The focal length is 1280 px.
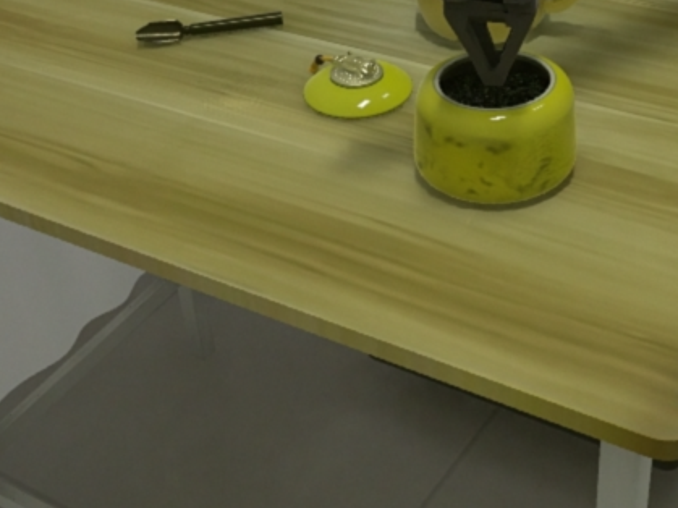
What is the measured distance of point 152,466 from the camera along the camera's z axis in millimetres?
1835

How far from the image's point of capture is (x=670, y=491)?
5.670ft

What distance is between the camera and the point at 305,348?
6.599 feet

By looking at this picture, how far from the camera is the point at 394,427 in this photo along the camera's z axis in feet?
6.102

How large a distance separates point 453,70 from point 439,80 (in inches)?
1.76

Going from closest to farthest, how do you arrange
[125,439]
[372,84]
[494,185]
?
[494,185], [372,84], [125,439]

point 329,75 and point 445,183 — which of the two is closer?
point 445,183

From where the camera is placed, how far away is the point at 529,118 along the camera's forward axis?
97.2cm

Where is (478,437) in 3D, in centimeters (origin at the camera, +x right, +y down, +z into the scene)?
(19.8, 26.2, 183.2)

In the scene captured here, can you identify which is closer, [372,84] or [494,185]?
[494,185]

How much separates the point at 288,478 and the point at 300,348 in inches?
10.67

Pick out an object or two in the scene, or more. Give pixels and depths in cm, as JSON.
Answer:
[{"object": "yellow tea caddy lid", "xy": [350, 78], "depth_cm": 114.6}, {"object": "black tea scoop", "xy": [170, 31], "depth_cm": 128.0}]

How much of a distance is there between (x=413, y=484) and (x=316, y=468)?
0.461 ft

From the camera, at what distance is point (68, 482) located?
1.822m

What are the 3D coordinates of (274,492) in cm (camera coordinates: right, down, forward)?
(-9.0, 33.2, 177.9)

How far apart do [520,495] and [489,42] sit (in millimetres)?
901

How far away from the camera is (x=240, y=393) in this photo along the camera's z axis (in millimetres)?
1941

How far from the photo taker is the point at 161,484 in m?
1.807
